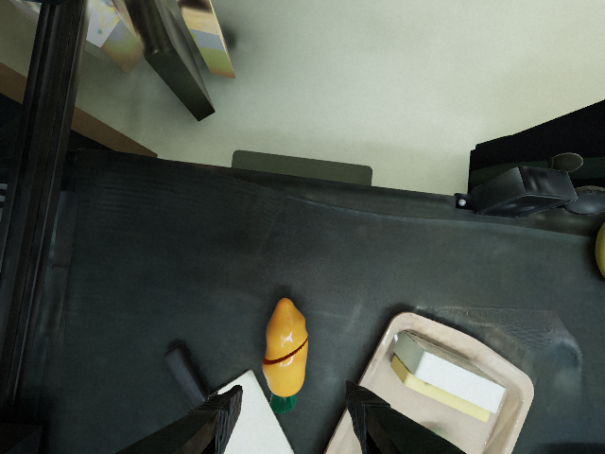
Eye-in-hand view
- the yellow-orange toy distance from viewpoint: 6in
